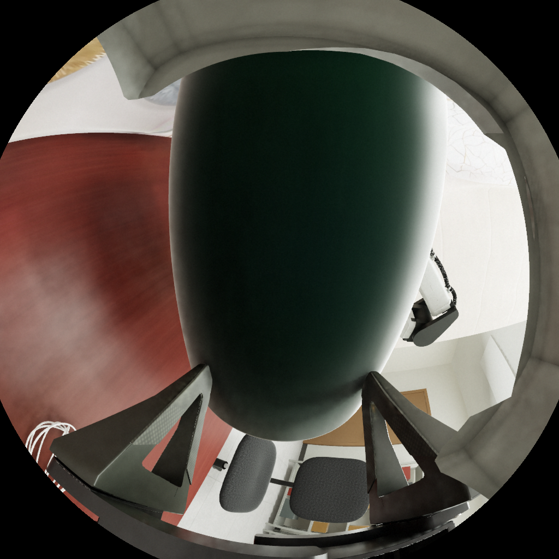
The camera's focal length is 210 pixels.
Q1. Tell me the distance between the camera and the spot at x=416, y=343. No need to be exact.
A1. 15 inches.

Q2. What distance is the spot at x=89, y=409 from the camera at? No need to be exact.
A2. 5 inches.

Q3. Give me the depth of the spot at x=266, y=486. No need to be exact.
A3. 29 inches.

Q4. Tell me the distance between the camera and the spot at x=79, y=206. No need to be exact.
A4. 5 inches.

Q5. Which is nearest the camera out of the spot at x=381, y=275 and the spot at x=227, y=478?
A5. The spot at x=381, y=275.

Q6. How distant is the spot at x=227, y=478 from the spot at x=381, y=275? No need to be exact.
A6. 39 inches.

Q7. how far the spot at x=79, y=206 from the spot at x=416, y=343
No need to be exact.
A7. 24 inches.

